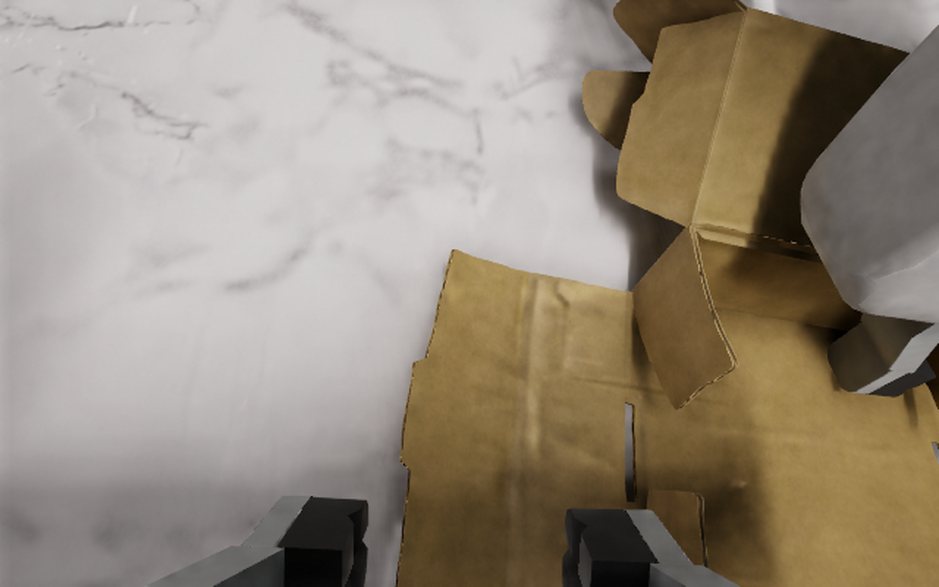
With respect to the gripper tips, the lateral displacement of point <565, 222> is 3.4 centimeters to the right.
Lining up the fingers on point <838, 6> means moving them 18.7 centimeters to the right and 17.9 centimeters up.
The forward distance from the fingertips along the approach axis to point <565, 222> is 8.2 centimeters.
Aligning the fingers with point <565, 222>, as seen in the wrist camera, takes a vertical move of 6.4 centimeters up.
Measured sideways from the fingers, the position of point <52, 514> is 9.9 centimeters to the left.
